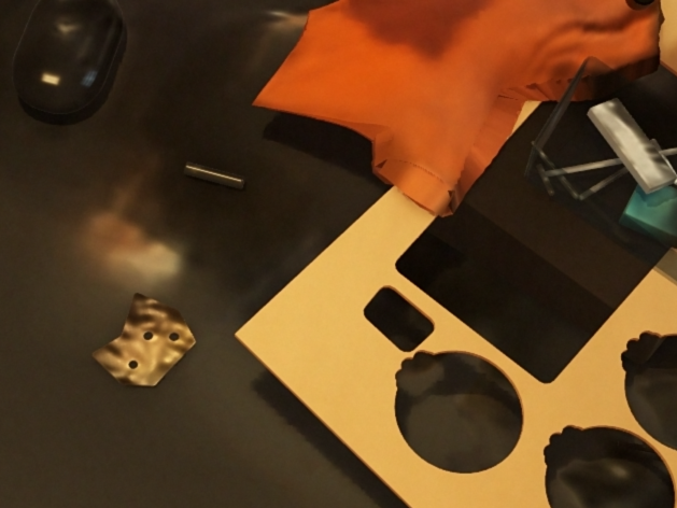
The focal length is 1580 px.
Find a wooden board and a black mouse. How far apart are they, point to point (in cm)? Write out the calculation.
Wooden board: pixel (307, 353), depth ≈ 88.0 cm
Black mouse: pixel (57, 32), depth ≈ 101.8 cm
Gap in the image plane ≈ 25.0 cm
Depth gap = 101.8 - 88.0 = 13.8 cm
Straight-line distance = √(gap in the image plane² + depth gap²) = √(25.0² + 13.8²) = 28.6 cm
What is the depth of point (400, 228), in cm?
91.5
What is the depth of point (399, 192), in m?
0.925
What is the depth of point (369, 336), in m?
0.886
